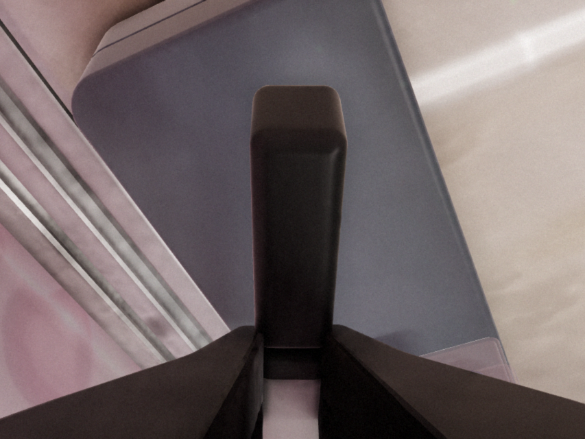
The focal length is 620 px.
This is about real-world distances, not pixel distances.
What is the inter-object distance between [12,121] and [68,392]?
0.130 m

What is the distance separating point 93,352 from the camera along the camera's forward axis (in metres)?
0.291

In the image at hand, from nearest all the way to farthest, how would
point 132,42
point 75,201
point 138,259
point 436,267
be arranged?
point 132,42 < point 436,267 < point 75,201 < point 138,259

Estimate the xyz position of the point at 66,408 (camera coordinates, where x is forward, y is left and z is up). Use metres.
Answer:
(0.050, 0.018, -0.015)

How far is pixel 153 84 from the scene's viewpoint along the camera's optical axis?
125 mm

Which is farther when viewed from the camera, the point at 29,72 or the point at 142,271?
the point at 142,271

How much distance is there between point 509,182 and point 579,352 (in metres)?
0.086

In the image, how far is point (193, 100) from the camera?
0.128 meters

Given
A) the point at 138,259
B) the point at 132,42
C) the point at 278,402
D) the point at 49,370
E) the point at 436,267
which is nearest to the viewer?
the point at 278,402

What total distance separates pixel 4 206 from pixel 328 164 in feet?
0.633

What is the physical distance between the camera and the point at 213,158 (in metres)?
0.137

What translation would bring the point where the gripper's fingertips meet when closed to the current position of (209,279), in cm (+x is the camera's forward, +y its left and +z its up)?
(4.8, 2.1, 1.0)

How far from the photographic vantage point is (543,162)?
0.583ft

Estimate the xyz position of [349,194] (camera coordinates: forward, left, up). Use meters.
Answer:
(0.144, -0.013, 0.006)

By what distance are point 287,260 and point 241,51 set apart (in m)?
0.052

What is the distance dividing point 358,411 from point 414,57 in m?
0.112

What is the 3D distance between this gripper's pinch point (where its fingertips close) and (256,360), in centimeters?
3.4

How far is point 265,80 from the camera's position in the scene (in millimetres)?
126

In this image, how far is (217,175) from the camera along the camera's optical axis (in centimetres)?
14.0

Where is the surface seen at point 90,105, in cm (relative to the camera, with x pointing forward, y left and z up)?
(12.8, 4.2, 2.4)

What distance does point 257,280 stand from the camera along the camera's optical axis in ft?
0.298

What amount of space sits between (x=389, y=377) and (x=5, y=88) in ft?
0.548

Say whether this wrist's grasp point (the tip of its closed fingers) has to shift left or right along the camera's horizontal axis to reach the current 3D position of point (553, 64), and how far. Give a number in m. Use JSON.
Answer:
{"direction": "right", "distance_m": 0.066}

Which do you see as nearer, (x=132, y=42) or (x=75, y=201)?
(x=132, y=42)

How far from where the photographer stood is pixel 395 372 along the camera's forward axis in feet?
0.213

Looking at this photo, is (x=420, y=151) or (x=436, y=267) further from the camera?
(x=436, y=267)

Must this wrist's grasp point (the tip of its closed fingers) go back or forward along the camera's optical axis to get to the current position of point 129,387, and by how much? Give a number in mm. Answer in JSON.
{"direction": "back", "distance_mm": 54}
